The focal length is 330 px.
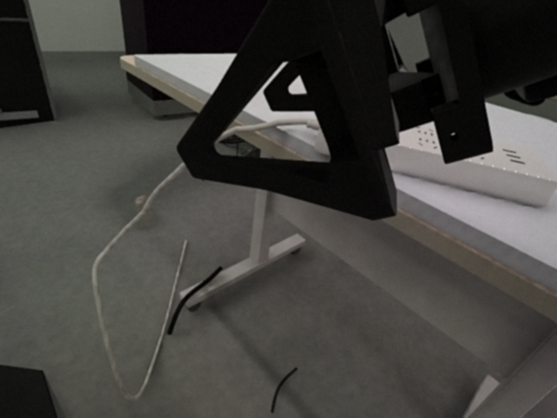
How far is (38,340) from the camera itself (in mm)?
872

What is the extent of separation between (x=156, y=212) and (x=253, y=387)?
2.772ft

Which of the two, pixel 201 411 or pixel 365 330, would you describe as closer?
pixel 201 411

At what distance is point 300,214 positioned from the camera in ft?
2.974

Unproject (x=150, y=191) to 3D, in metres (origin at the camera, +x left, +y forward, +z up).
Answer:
(0.600, 1.531, 0.083)

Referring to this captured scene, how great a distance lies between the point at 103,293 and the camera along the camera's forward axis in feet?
3.354

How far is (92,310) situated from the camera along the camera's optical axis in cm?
96.9

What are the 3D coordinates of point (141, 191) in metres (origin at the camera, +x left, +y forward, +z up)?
(0.637, 1.522, 0.083)

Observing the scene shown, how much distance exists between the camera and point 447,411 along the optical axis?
856 millimetres

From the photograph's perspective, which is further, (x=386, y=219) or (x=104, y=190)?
(x=104, y=190)

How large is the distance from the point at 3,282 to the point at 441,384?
133.3 centimetres

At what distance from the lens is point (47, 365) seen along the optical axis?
823mm

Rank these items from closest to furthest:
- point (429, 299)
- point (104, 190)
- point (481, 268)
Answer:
1. point (481, 268)
2. point (429, 299)
3. point (104, 190)

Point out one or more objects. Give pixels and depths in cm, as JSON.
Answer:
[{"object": "white power strip cord", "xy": [157, 189], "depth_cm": 44.4}]

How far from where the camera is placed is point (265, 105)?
0.441 meters

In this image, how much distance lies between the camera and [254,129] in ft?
1.211

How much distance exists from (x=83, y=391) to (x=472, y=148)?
97.6 cm

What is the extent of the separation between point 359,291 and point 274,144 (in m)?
0.917
